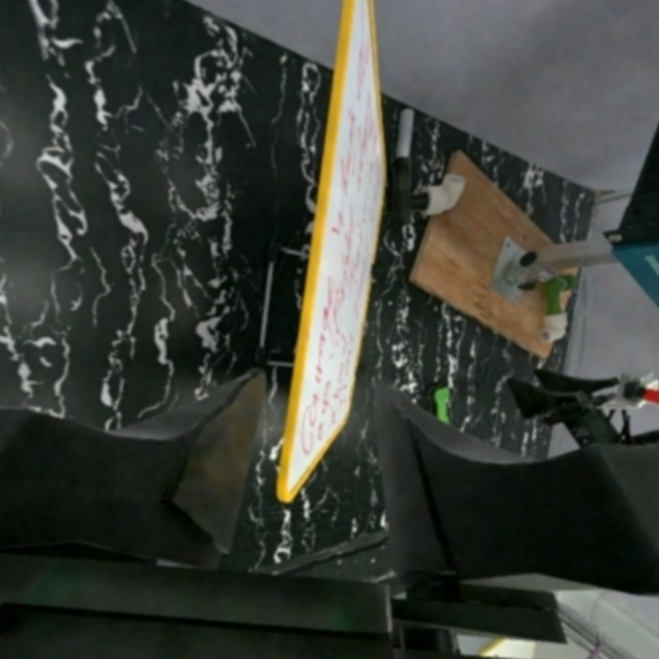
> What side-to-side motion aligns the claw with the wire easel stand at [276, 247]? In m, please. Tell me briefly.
0.065 m left.
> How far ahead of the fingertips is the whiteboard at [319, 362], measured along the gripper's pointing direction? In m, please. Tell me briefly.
0.063 m forward.
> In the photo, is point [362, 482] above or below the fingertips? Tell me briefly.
Point [362, 482] appears below the fingertips in the photo.
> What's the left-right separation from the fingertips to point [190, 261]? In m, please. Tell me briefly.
I'd say 0.159 m left.
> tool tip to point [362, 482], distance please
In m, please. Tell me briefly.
About 0.445 m straight-line.
